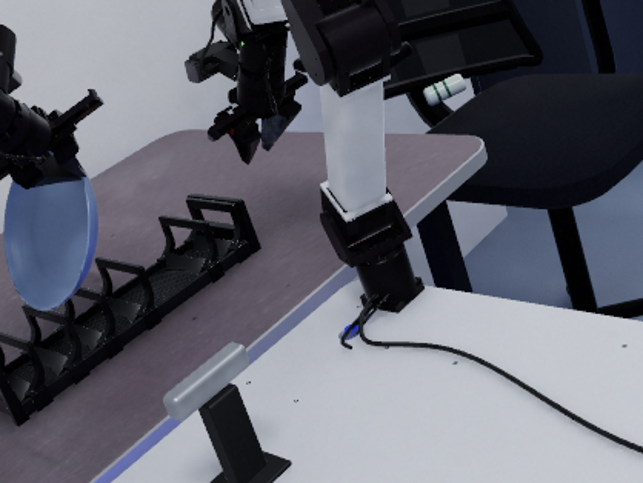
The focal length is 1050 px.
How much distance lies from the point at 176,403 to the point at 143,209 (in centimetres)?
83.1

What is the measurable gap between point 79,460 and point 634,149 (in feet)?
3.624

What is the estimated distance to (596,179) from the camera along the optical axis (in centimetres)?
175.7

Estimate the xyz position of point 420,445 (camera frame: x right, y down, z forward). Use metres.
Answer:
(0.090, 0.182, 0.979)

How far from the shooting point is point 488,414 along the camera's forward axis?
986 millimetres

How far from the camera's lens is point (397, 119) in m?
2.633

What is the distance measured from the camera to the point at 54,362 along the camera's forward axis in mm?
1317

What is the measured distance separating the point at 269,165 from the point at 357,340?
627 millimetres

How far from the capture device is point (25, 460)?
3.837 ft

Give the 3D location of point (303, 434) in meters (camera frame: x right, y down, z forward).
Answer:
(-0.016, 0.184, 1.050)

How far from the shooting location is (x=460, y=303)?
3.841 feet

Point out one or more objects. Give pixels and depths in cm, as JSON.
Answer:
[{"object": "blue plate", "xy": [37, 262], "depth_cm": 132.7}, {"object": "black plate rack", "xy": [8, 389], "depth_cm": 122.2}]

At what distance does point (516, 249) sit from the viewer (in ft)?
9.272

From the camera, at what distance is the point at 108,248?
5.360 ft
